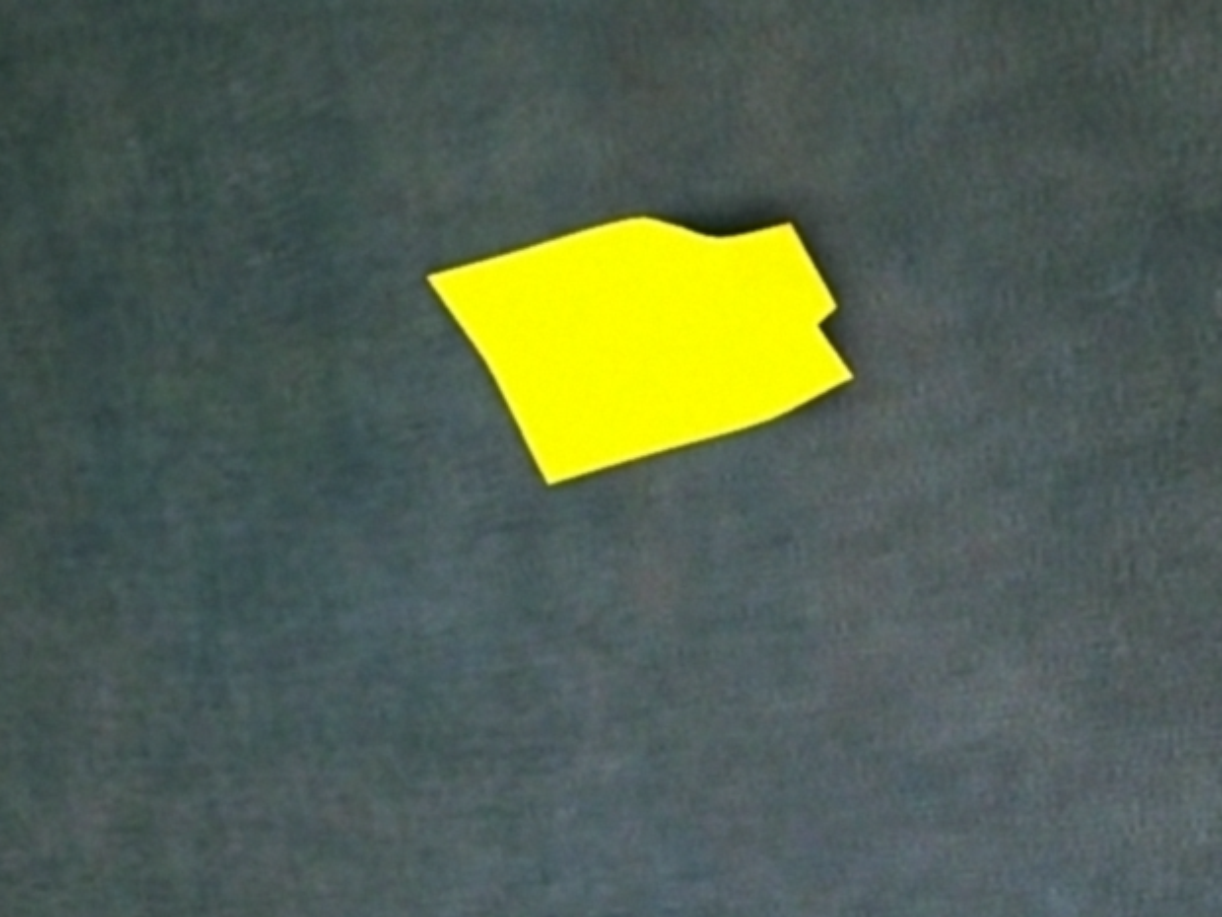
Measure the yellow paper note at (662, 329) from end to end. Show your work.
Actual size ≈ 6.7 cm
Endpoints: (495, 378), (823, 283)
Size in the image = sqrt((823 - 495)^2 + (378 - 283)^2) = 341 px
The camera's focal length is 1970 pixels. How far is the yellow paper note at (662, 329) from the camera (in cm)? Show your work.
Distance from the camera = focal length * actual size / size in the image = 1970 * 6.7 / 341 = 38.7 cm
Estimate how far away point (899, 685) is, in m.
0.410
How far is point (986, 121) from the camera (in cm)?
36.4
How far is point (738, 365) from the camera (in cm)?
38.2
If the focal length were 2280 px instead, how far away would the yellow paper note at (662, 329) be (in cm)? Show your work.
Distance from the camera = focal length * actual size / size in the image = 2280 * 6.7 / 341 = 44.8 cm
